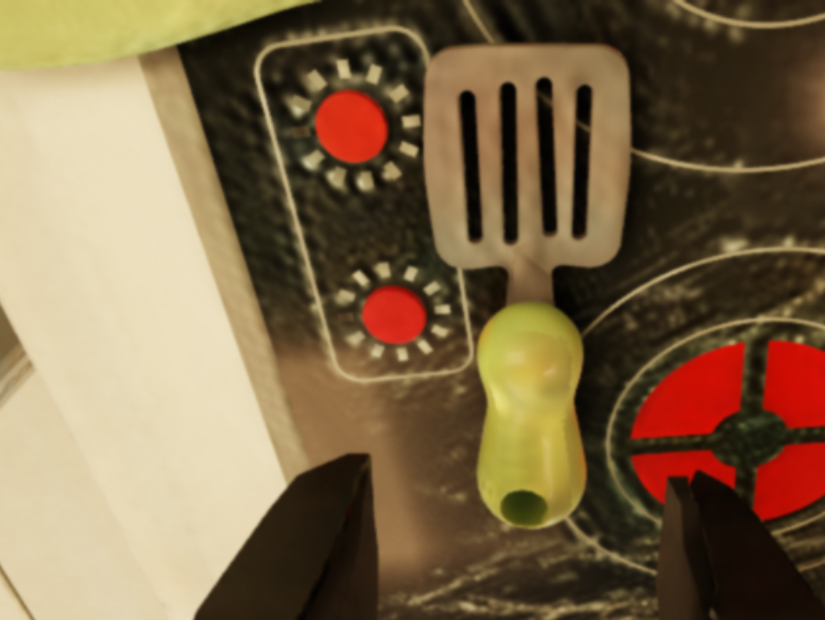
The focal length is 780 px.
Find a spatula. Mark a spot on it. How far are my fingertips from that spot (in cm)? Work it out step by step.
Where the fingertips would meet: pixel (518, 505), depth ≈ 12.3 cm
Spatula: pixel (516, 355), depth ≈ 13.5 cm
Forward = object depth - fingertip depth = 13.5 - 12.3 = 1.2 cm
Right of the fingertips ≈ 0.0 cm
Down from the fingertips ≈ -2.3 cm
Straight-line distance = sqrt(forward^2 + right^2 + down^2) = sqrt(1.2^2 + 0.0^2 + (-2.3)^2) = 2.6 cm
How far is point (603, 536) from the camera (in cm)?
18.5
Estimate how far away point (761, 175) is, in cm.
13.6
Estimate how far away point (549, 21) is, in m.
0.12
